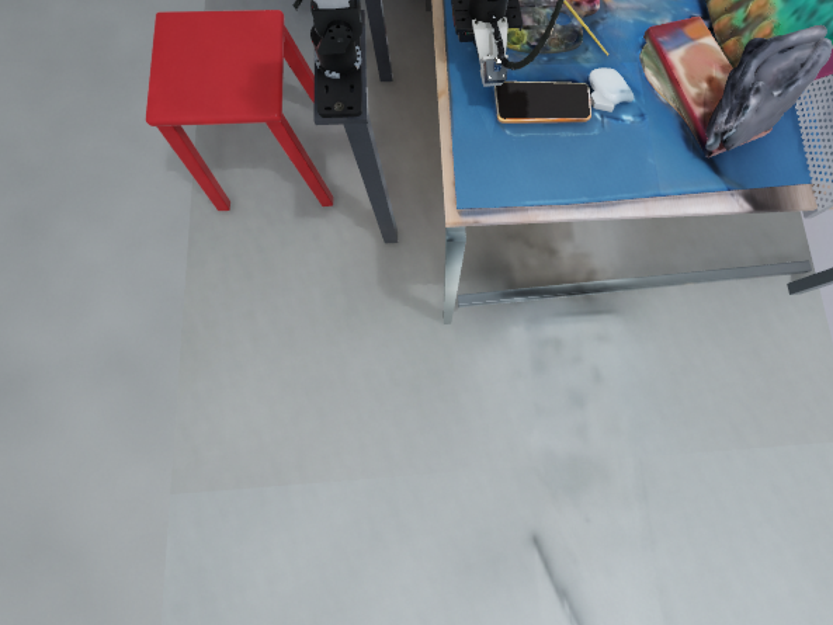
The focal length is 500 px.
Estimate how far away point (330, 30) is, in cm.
69.8
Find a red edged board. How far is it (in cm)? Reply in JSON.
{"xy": [698, 96], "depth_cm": 80.1}
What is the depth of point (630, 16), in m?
0.873
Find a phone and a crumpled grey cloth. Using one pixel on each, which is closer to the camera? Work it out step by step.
Phone: at (547, 108), depth ≈ 80.5 cm
Crumpled grey cloth: at (748, 111), depth ≈ 70.7 cm
Comparison: 70.7 < 80.5
Closer to the camera: crumpled grey cloth
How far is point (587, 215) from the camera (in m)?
0.779
